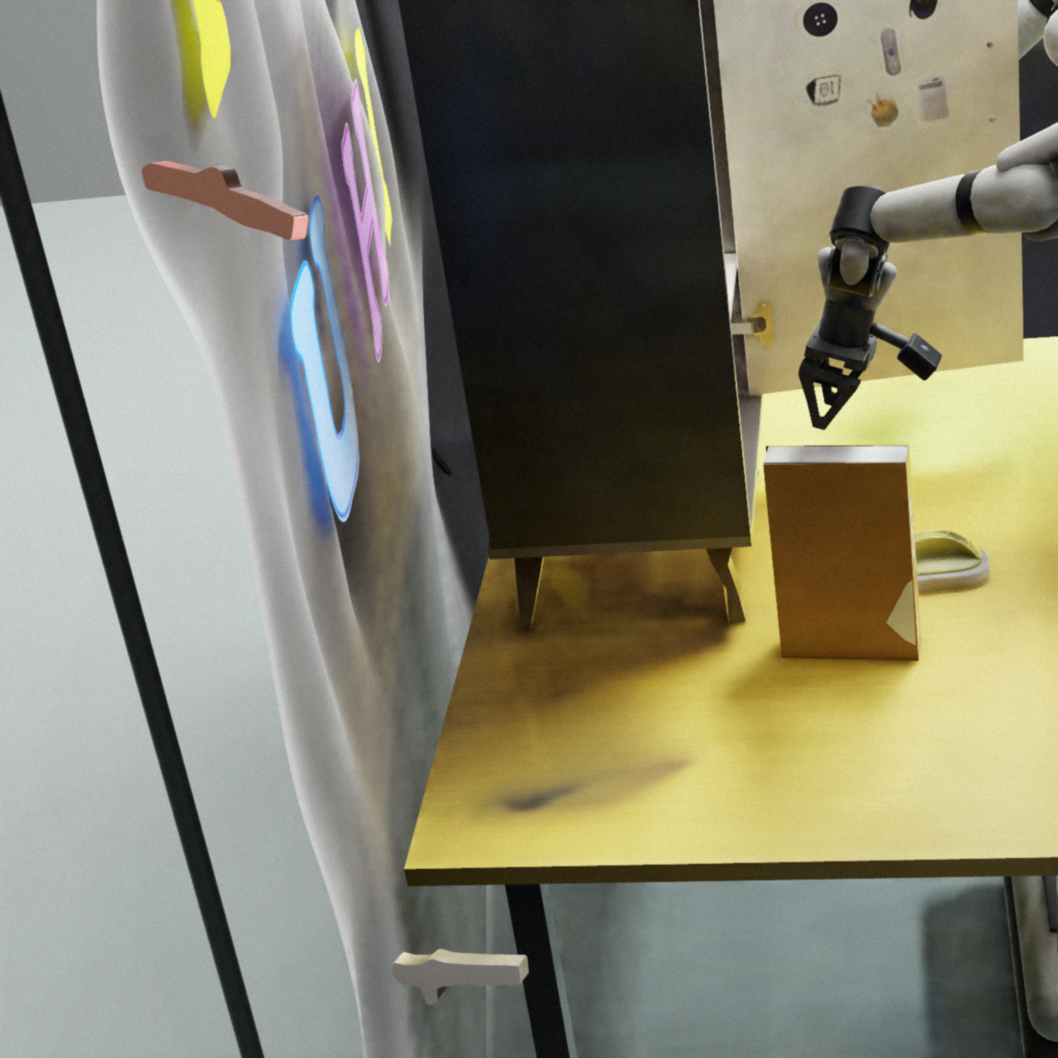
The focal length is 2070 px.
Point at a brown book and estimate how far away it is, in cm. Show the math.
Pixel: (819, 571)
Edges: (772, 557), (915, 548)
Size in pixels = √((915 - 772)² + (557 - 548)²) = 143 px
True size ≈ 16.5 cm
Depth = focal length × true size / size in pixels = 2070 × 16.5 / 143 = 238.8 cm
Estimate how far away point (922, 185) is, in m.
2.108
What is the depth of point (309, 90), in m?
2.381
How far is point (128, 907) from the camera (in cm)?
343.6
